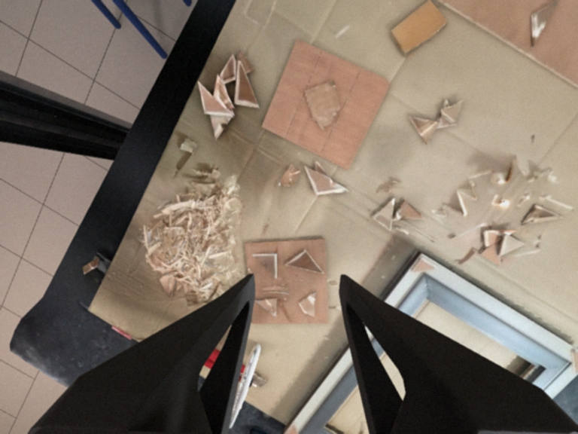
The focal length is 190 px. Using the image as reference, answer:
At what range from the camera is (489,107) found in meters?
0.250

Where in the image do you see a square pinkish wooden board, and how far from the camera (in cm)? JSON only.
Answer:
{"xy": [307, 62], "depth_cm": 24.9}

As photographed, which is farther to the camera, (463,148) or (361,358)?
(463,148)

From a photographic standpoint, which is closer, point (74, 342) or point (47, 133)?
point (74, 342)

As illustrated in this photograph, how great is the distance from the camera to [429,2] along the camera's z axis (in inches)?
9.16

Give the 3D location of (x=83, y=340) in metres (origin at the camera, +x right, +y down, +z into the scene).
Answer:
(-0.370, 0.222, 0.335)

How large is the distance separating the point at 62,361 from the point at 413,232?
651 mm

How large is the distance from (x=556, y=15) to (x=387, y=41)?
7.88 inches

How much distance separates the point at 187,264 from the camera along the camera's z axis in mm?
295

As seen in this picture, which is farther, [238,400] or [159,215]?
[159,215]

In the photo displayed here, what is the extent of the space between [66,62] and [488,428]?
180.1 centimetres

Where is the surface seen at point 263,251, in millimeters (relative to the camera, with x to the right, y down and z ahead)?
(-40, 53, 287)

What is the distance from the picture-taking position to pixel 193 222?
11.37 inches

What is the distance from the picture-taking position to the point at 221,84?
9.81 inches

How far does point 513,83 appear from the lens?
245 mm

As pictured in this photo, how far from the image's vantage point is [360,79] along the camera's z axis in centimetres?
24.9

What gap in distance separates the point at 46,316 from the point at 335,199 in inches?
21.34

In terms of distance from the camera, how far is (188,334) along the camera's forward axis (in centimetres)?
5.3
